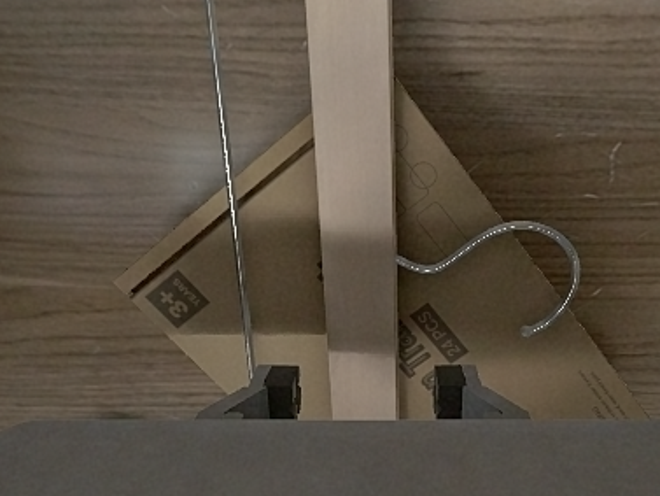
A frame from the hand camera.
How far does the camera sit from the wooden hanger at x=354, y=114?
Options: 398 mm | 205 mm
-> 205 mm
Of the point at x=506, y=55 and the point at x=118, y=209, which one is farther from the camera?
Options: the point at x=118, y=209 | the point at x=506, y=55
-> the point at x=118, y=209
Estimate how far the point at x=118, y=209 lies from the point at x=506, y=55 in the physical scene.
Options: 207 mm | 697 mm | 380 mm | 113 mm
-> 207 mm
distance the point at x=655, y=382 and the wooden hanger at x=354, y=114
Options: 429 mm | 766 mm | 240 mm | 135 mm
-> 240 mm
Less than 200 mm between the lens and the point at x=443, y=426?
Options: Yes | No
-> Yes
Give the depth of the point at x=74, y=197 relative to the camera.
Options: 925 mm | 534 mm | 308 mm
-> 308 mm
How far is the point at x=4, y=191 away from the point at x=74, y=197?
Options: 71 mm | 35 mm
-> 35 mm
